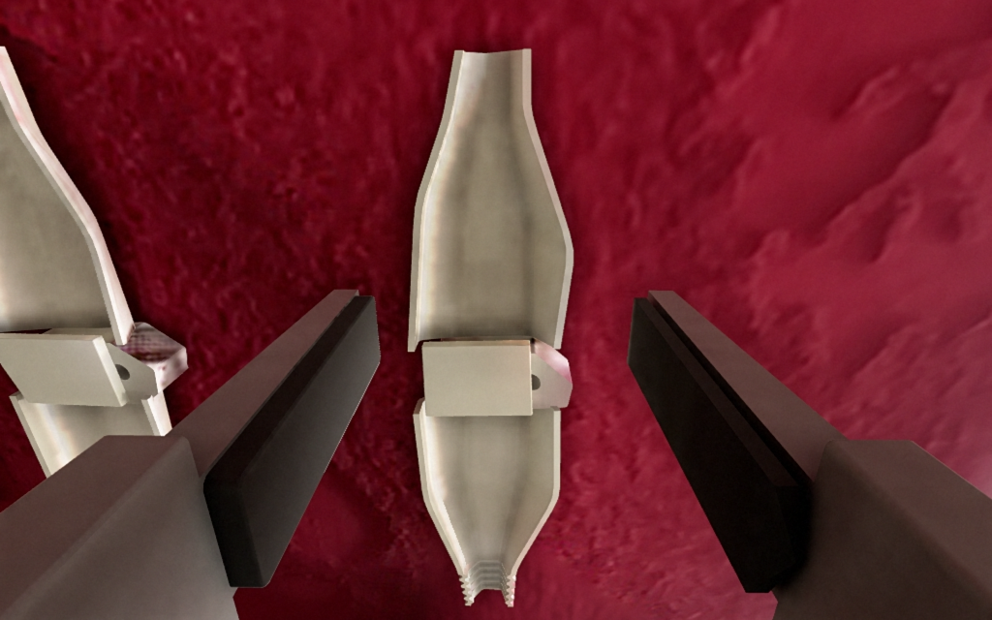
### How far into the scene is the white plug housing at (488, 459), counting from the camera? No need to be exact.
About 0.12 metres

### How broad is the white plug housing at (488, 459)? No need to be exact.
About 0.03 metres

